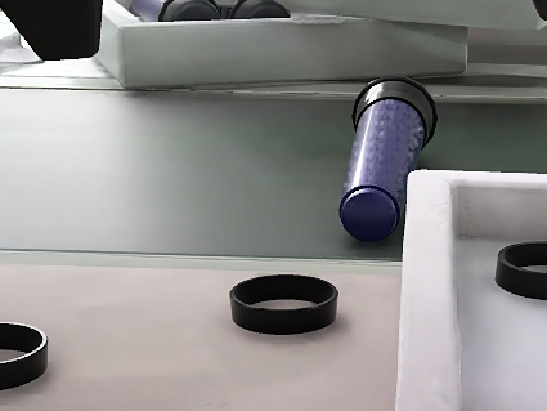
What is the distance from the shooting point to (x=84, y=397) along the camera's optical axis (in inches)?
19.79

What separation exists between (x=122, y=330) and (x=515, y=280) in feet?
0.510

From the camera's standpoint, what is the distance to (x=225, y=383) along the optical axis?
0.512m

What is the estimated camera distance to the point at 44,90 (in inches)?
42.26

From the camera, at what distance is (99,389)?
20.03 inches

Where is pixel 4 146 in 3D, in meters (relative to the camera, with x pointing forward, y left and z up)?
(0.909, 0.169, 0.037)

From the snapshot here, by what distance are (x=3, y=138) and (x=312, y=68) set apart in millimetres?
265

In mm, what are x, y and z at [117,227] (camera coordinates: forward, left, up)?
(739, 80, -11)

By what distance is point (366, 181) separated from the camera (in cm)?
70.3

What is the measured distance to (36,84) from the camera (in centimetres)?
108.7

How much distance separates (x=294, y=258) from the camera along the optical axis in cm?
65.5

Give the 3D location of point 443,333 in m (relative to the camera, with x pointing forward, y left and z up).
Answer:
(0.429, -0.052, -0.039)

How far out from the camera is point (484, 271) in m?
0.567

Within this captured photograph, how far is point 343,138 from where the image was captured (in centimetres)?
92.2

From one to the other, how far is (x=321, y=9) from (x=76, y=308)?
1.850 ft
